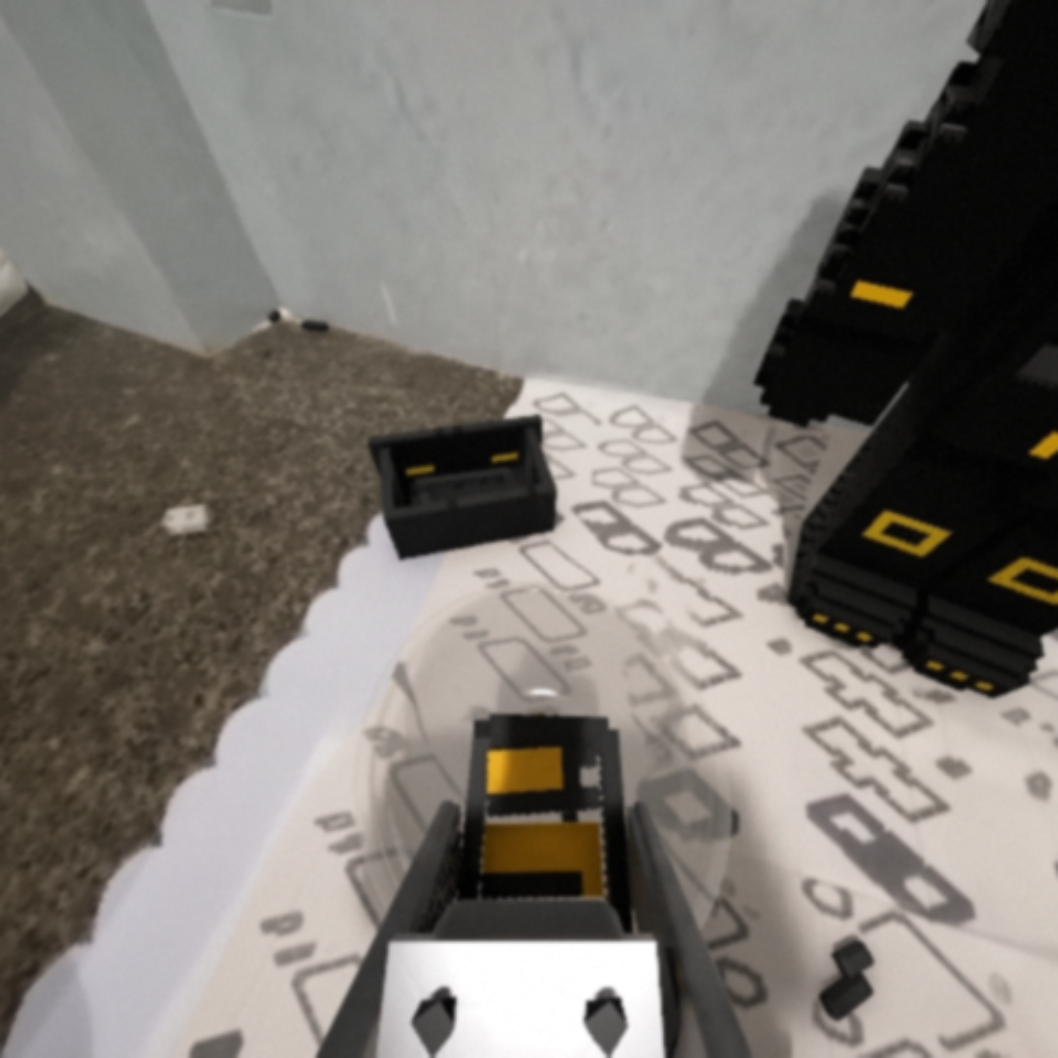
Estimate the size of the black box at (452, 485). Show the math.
Real span: about 10.8 cm
Edge pixels: (381, 499), (548, 468)
Apparent span = sqrt((548 - 381)^2 + (499 - 468)^2) = 170 px
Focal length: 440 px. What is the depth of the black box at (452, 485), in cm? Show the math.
Depth = focal length * real span / apparent span = 440 * 10.8 / 170 = 28.0 cm
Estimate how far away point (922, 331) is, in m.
0.17
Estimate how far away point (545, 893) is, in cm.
13.9
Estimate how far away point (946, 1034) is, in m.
0.18
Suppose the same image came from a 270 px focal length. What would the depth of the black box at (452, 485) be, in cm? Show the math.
Depth = focal length * real span / apparent span = 270 * 10.8 / 170 = 17.2 cm
